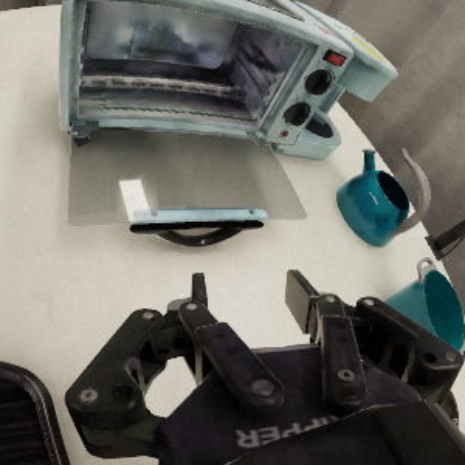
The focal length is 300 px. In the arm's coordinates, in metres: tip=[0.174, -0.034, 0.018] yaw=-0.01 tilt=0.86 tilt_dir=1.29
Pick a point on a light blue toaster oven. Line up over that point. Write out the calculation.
Light blue toaster oven: at (233, 84)
Going straight down, the gripper lands at: (193, 329)
Gap right in the image: about 0.072 m
Gap up in the image: about 0.383 m
Image right, in the arm's axes = (cos(yaw), sin(yaw)) = (cos(-0.01), sin(-0.01)) = (1.000, -0.010)
Image up, in the arm's axes = (-sin(yaw), cos(yaw)) = (0.010, 1.000)
Move = gap right * image right + gap up * image up = 0.072 * (1.000, -0.010) + 0.383 * (0.010, 1.000) = (0.076, 0.382) m
New position = tip + move = (0.174, -0.034) + (0.076, 0.382) = (0.250, 0.348) m
Distance to move = sqrt(0.076^2 + 0.382^2) = 0.389 m
Lined up to begin with (within 0.02 m)? 0.389 >= 0.02, so no
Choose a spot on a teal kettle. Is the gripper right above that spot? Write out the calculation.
Teal kettle: at (382, 222)
Going straight down, the gripper lands at: (193, 329)
Gap right in the image: about 0.273 m
Gap up in the image: about 0.139 m
Image right, in the arm's axes = (cos(yaw), sin(yaw)) = (cos(-0.01), sin(-0.01)) = (1.000, -0.010)
Image up, in the arm's axes = (-sin(yaw), cos(yaw)) = (0.010, 1.000)
Move = gap right * image right + gap up * image up = 0.273 * (1.000, -0.010) + 0.139 * (0.010, 1.000) = (0.274, 0.136) m
New position = tip + move = (0.174, -0.034) + (0.274, 0.136) = (0.448, 0.102) m
Distance to move = sqrt(0.274^2 + 0.136^2) = 0.306 m
Lined up (within 0.02 m)? 0.306 >= 0.02, so no
